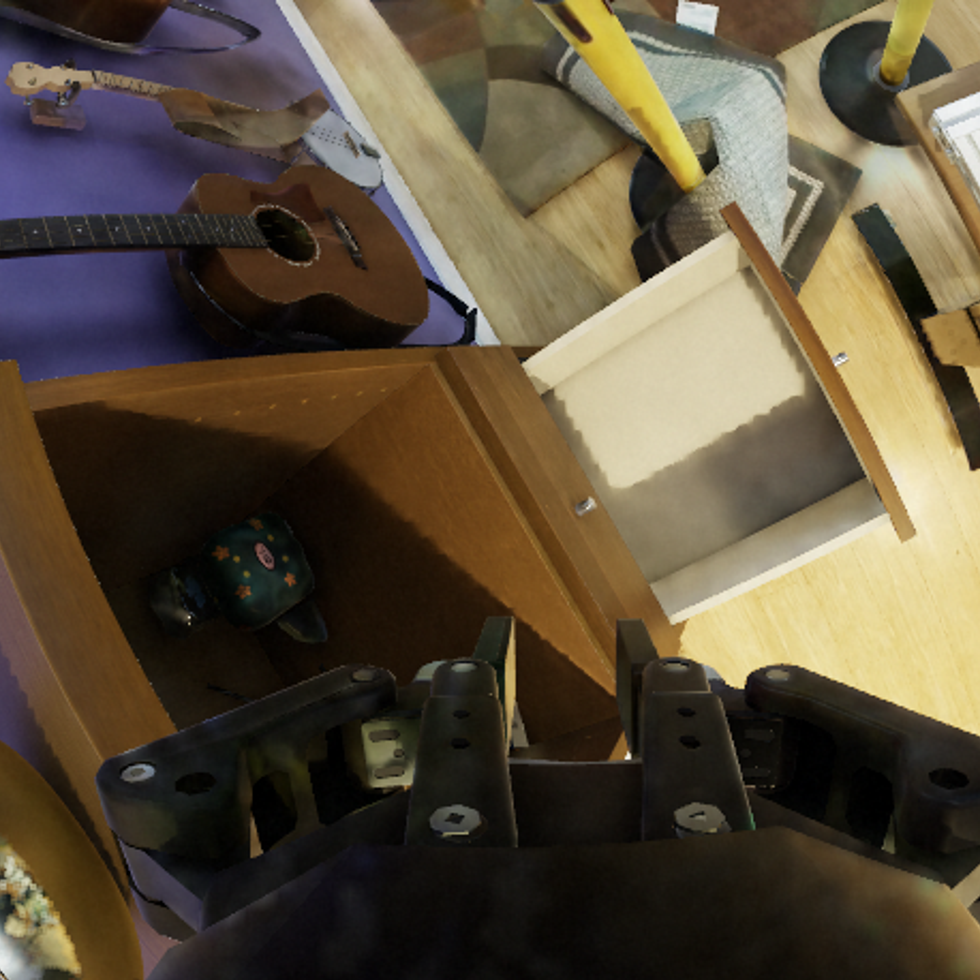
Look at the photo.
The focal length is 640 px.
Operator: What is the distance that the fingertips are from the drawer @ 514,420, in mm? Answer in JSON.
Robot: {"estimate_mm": 413}
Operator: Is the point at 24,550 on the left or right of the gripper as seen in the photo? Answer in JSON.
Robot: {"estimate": "left"}
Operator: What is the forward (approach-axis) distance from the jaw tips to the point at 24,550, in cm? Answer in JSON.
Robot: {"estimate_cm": 1.0}
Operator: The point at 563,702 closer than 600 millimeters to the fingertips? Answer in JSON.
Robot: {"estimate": true}
